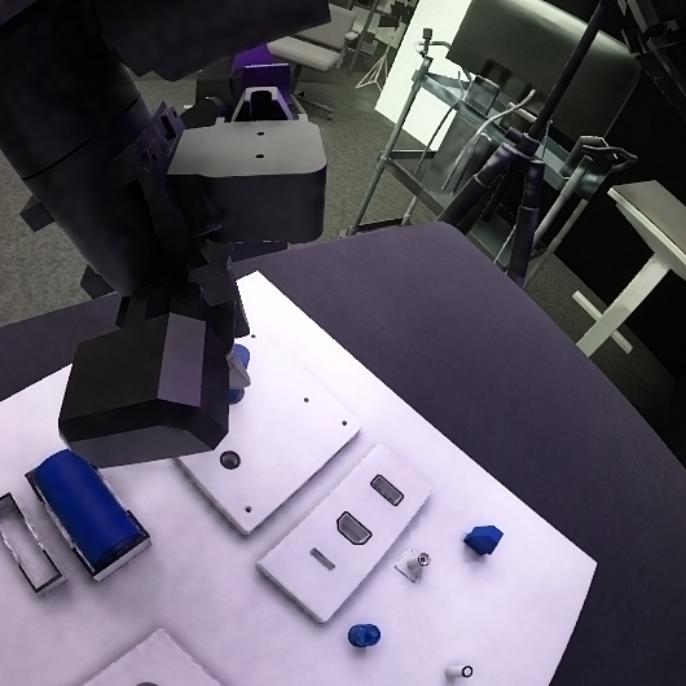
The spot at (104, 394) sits 12.3 centimeters from the camera.
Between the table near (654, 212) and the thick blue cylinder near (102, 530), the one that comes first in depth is the thick blue cylinder.
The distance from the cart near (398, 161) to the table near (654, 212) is 99.4 centimeters.
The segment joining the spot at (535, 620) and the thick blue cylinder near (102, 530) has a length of 27.4 centimeters.
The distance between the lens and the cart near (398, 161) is 158.2 centimeters.
